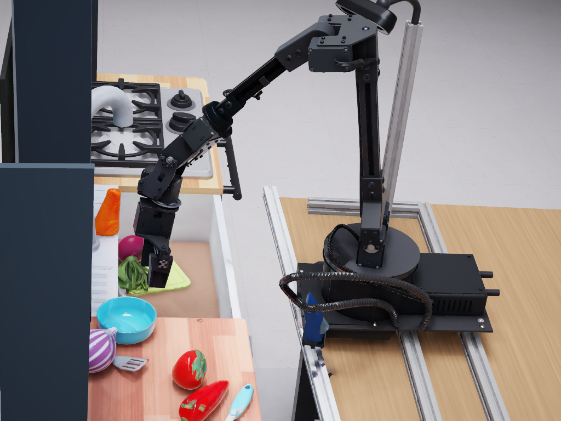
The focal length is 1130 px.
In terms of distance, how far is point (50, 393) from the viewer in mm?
1047

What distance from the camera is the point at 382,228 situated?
140.6 cm

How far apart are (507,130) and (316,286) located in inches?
71.47

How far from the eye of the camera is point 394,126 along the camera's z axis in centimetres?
157.3

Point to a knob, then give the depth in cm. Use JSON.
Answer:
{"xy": [179, 101], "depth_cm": 189.2}

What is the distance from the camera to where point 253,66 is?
3361 millimetres

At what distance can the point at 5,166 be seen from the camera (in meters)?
0.936

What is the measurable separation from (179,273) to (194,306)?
0.077m

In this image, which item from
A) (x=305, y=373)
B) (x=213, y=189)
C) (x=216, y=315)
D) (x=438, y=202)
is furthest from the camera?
(x=438, y=202)

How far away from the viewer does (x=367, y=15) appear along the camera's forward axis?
1413 mm

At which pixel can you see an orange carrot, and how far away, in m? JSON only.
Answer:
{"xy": [112, 224], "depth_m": 1.564}

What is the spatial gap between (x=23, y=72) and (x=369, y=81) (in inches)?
15.52

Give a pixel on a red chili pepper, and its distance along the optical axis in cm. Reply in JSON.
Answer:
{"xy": [193, 406], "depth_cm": 125.4}

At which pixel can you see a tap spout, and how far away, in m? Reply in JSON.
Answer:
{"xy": [101, 94], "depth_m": 1.453}

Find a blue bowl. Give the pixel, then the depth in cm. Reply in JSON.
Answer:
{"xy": [131, 317], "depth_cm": 142.0}

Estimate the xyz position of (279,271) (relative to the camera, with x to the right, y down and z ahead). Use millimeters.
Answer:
(-3, 134, 2470)

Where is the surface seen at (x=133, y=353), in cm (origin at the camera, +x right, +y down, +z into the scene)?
(-17.8, 17.3, 136.5)

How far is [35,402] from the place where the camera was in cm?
104.9

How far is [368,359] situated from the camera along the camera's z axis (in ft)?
4.716

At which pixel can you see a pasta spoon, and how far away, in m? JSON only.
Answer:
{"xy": [241, 397], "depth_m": 1.299}

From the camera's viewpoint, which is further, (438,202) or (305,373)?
(438,202)

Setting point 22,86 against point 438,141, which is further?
point 438,141

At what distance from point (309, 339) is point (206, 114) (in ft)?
1.013
